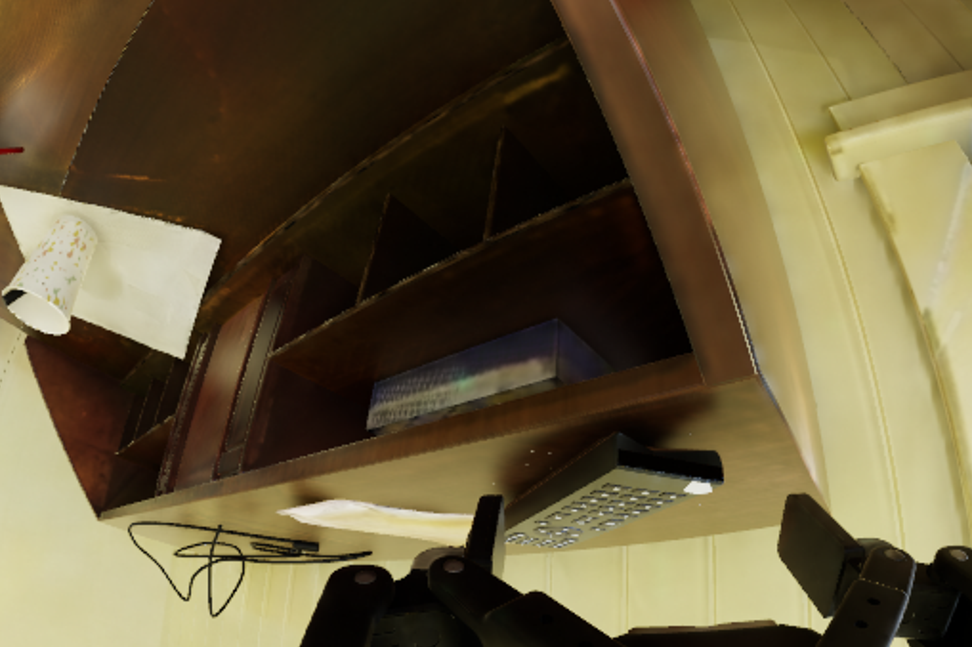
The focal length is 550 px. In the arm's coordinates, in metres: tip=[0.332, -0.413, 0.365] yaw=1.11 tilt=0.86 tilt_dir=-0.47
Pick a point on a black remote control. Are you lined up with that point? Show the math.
Black remote control: pixel (552, 516)
Going straight down, the gripper lands at: (612, 49)
Gap right in the image ≈ -0.028 m
Gap up in the image ≈ -0.091 m
Image right, in the arm's axes = (cos(yaw), sin(yaw)) = (cos(1.11), sin(1.11)) = (0.445, 0.896)
Image up, in the arm's axes = (-sin(yaw), cos(yaw)) = (-0.896, 0.445)
Move = gap right × image right + gap up × image up = -0.028 × (0.445, 0.896) + (-0.091) × (-0.896, 0.445) = (0.069, -0.066) m
Target = tip + move = (0.332, -0.413) + (0.069, -0.066) = (0.401, -0.479) m
Distance to move = √(0.069² + (-0.066)²) = 0.095 m
Lined up (within 0.02 m)? 0.095 ≥ 0.02, so no
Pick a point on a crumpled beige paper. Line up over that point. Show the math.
Crumpled beige paper: pixel (363, 514)
Going straight down, the gripper lands at: (612, 49)
Gap right in the image ≈ -0.162 m
Gap up in the image ≈ -0.209 m
Image right, in the arm's axes = (cos(yaw), sin(yaw)) = (cos(1.11), sin(1.11)) = (0.445, 0.896)
Image up, in the arm's axes = (-sin(yaw), cos(yaw)) = (-0.896, 0.445)
Move = gap right × image right + gap up × image up = -0.162 × (0.445, 0.896) + (-0.209) × (-0.896, 0.445) = (0.115, -0.238) m
Target = tip + move = (0.332, -0.413) + (0.115, -0.238) = (0.447, -0.651) m
Distance to move = √(0.115² + (-0.238)²) = 0.264 m
Lined up to begin with (within 0.02 m)? 0.264 ≥ 0.02, so no
